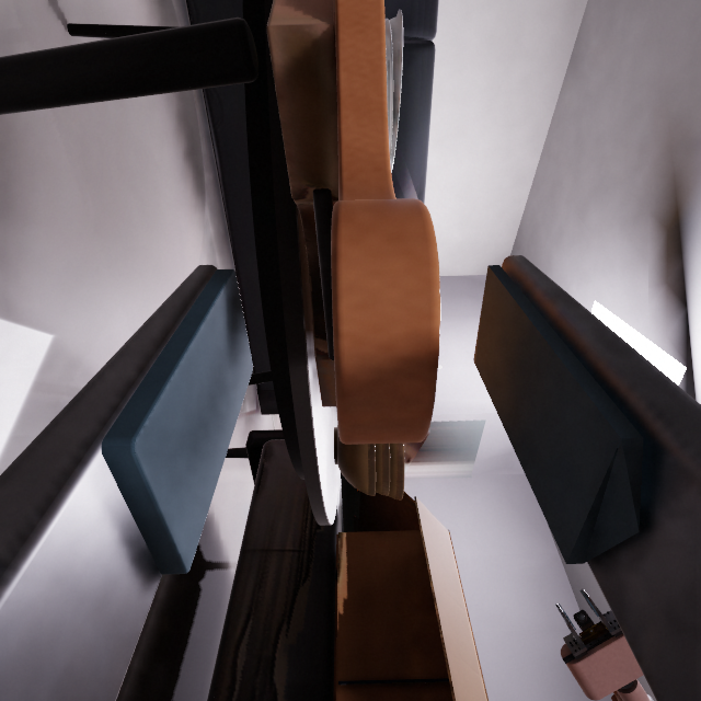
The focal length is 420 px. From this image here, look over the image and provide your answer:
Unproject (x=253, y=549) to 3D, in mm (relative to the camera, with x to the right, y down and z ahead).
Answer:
(-215, 442, 938)

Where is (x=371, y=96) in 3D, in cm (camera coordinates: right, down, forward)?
(0.6, -7.5, 12.5)

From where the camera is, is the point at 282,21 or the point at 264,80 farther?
the point at 264,80

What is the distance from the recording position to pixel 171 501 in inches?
1.80

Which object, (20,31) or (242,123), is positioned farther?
(242,123)

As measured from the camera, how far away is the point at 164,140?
42.83 inches

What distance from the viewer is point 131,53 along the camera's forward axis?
0.210 metres

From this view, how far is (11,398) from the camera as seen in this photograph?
1.894 feet

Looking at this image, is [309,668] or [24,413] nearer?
[24,413]

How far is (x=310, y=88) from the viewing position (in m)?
0.142

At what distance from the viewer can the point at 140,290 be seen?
942 millimetres

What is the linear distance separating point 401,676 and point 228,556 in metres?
1.016

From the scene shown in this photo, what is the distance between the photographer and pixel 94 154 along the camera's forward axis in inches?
30.84

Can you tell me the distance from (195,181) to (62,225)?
686 millimetres

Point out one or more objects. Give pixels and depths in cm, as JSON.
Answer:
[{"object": "brown bowl", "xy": [382, 468], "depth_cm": 51.7}]

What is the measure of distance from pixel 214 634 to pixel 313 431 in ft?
4.695

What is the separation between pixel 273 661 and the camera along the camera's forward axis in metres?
0.757

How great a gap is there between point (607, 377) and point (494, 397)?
0.028 m
